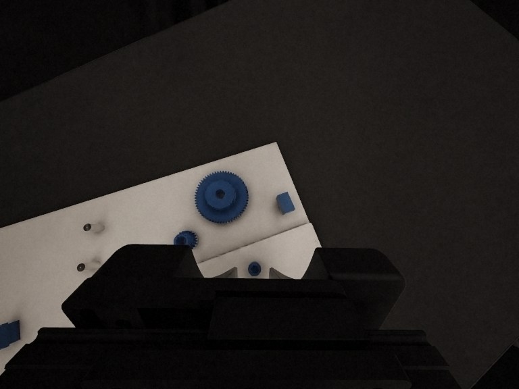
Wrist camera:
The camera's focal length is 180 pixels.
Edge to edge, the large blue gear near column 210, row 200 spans 6.2 cm.
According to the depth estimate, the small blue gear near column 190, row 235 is 19.7 cm from the camera.
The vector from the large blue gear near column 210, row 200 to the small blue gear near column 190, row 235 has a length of 4.4 cm.
